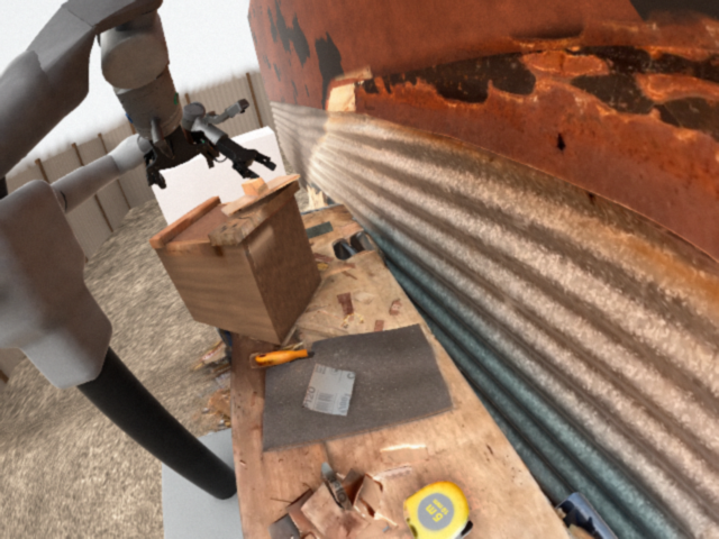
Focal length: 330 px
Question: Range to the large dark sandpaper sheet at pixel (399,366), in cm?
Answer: The large dark sandpaper sheet at pixel (399,366) sits about 50.6cm away.

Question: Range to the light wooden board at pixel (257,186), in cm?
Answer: The light wooden board at pixel (257,186) sits about 53.7cm away.

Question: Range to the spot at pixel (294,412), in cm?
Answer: The spot at pixel (294,412) sits about 46.0cm away.

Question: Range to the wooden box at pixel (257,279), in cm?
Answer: The wooden box at pixel (257,279) sits about 52.8cm away.

